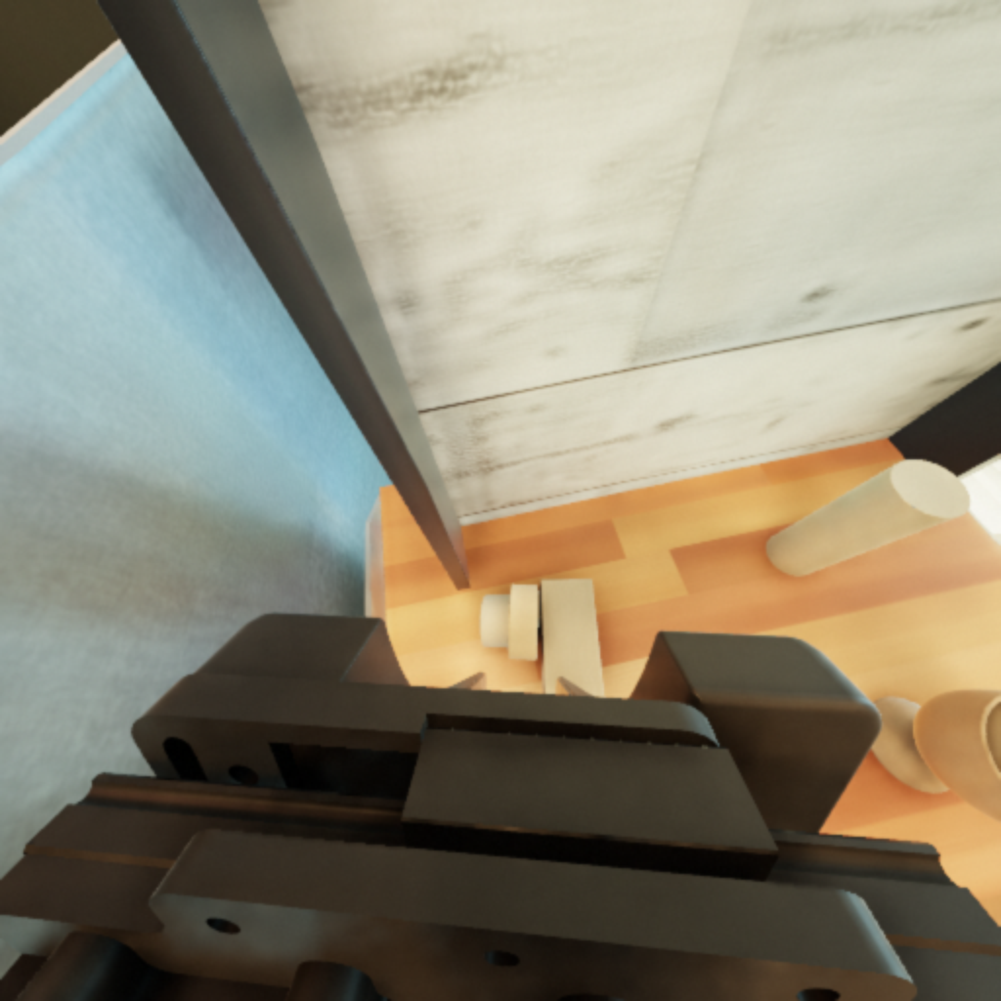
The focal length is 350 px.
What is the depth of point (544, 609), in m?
0.195
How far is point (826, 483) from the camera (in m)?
0.251
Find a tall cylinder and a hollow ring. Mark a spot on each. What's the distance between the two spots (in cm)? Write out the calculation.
Tall cylinder: pixel (876, 524), depth: about 16.2 cm
Hollow ring: pixel (528, 597), depth: about 18.9 cm
Offset across the image: about 16.3 cm
Depth offset = 18.9 - 16.2 = 2.7 cm
Total distance = sqrt(offset across the image^2 + depth offset^2) = sqrt(16.3^2 + 2.7^2) = 16.5 cm
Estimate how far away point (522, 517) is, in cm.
25.3
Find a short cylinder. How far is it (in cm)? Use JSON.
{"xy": [489, 616], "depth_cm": 19.2}
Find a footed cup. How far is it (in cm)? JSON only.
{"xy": [955, 745], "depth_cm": 14.1}
